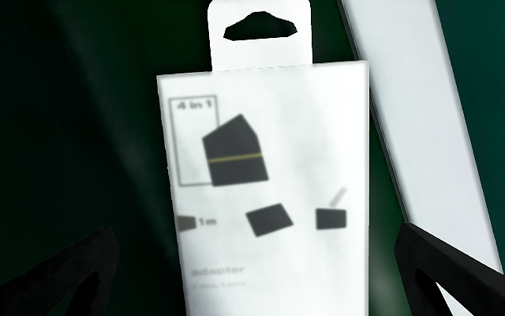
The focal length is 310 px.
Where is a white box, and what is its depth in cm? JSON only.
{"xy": [261, 131], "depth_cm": 14.4}
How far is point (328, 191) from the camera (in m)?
0.149
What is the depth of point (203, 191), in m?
0.149
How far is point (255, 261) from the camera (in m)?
0.156
